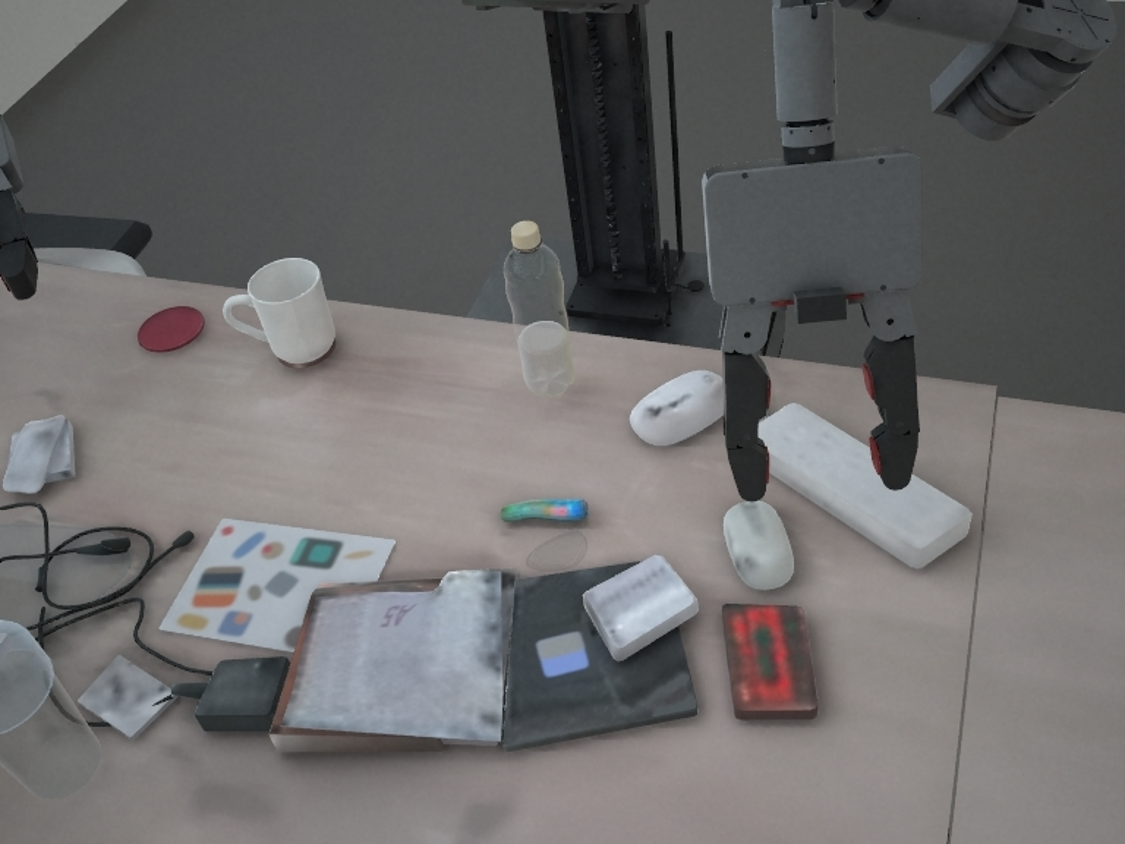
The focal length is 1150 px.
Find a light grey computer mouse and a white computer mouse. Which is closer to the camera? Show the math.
Light grey computer mouse: at (755, 550), depth: about 111.0 cm
White computer mouse: at (695, 400), depth: about 126.0 cm
Comparison: 111.0 < 126.0
Closer: light grey computer mouse
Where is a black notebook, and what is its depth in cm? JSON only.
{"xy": [551, 639], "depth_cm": 108.5}
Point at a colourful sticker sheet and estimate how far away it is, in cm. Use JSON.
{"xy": [254, 583], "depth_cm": 118.7}
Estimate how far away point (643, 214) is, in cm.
181.2
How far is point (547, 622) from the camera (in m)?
1.100
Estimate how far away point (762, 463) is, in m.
1.035
